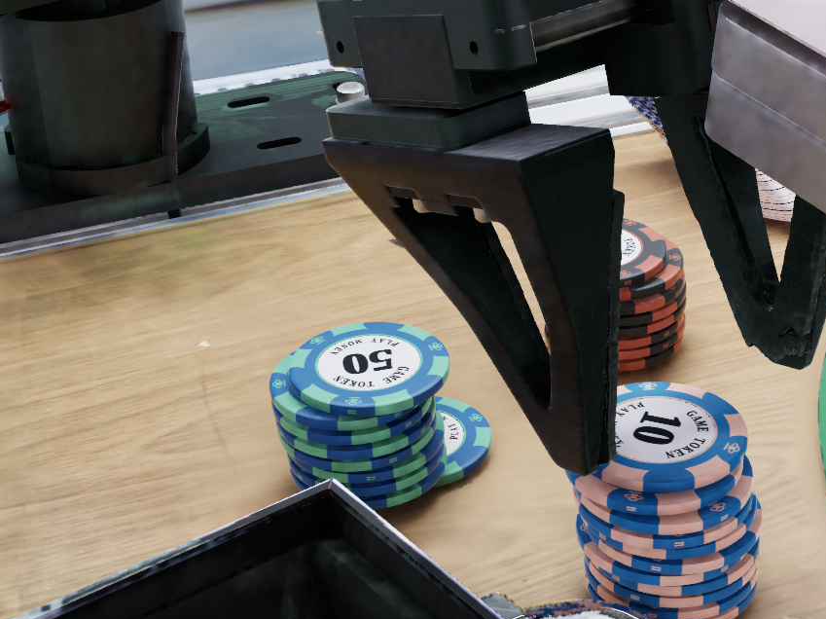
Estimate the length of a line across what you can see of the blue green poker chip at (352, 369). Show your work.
Actual size ≈ 4.0 cm
Edges: (287, 369), (450, 369)
Apparent size = 450 − 287 = 163 px
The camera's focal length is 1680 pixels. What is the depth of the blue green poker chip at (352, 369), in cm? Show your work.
Depth = focal length × actual size ÷ apparent size = 1680 × 4.0 ÷ 163 = 41.2 cm
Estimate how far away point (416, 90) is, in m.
0.309
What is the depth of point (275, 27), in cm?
72.2
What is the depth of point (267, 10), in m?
0.741
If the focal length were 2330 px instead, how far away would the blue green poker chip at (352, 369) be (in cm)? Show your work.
Depth = focal length × actual size ÷ apparent size = 2330 × 4.0 ÷ 163 = 57.2 cm
